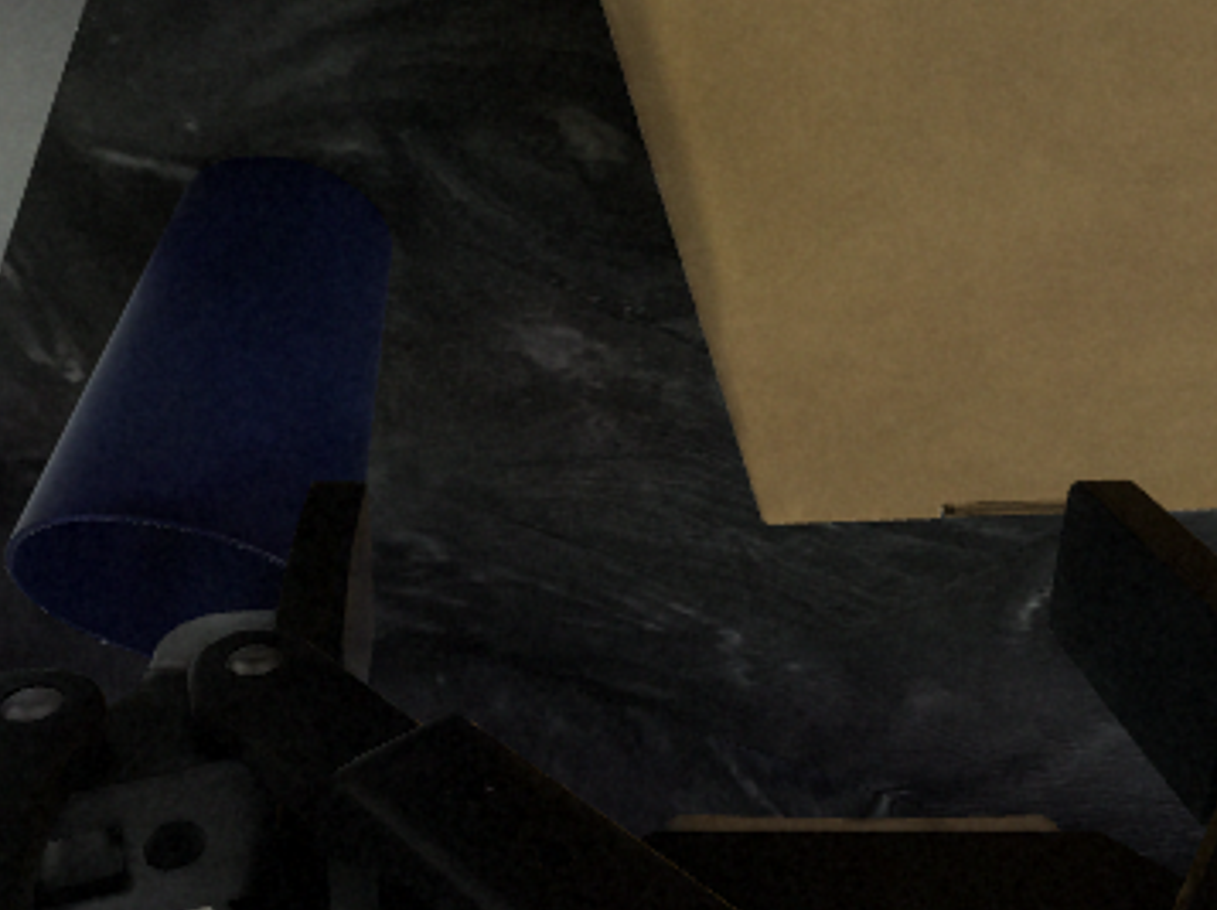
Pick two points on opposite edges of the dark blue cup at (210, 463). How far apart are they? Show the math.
Actual size ≈ 13.5 cm
Edge pixels: (119, 647), (350, 184)
Apparent size = sqrt((350 - 119)^2 + (647 - 184)^2) = 517 px
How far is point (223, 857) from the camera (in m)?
0.11
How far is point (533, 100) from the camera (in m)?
0.31
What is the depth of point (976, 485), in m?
0.28
